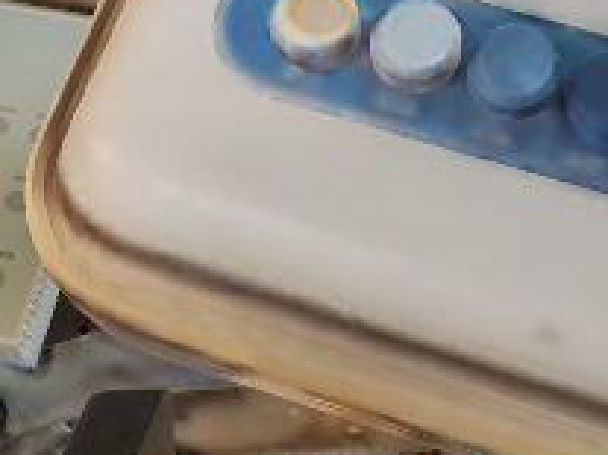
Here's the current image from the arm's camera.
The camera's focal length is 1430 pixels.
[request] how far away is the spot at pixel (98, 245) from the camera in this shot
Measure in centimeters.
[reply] Approximately 26.3 cm.
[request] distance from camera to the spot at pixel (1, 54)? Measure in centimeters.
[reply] Approximately 32.4 cm.
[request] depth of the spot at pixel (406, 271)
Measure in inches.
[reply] Approximately 10.1 in.
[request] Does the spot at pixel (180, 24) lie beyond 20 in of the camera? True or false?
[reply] False.
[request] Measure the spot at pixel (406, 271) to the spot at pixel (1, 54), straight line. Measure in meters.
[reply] Approximately 0.118 m.
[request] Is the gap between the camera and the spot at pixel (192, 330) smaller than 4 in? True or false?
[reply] False.
